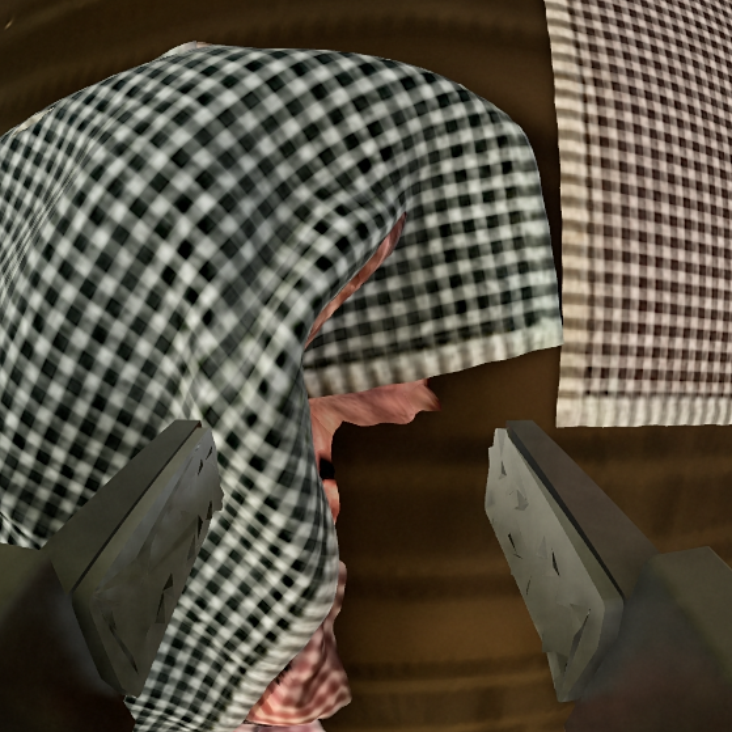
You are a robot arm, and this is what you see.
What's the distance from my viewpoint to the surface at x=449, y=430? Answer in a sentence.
Its depth is about 7.1 inches.

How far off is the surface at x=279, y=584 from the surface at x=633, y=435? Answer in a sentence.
I'd say 6.4 inches.

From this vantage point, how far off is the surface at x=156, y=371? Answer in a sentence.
I'd estimate 5.2 inches.

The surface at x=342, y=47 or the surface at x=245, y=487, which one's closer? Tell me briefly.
The surface at x=245, y=487.

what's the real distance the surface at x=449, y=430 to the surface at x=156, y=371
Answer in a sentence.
It's about 4.4 inches.

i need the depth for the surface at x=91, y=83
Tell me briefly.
6.2 inches from the camera.

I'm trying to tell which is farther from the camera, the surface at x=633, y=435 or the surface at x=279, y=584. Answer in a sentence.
That would be the surface at x=633, y=435.

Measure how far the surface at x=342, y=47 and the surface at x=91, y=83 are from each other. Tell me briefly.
Estimated: 4.6 inches.

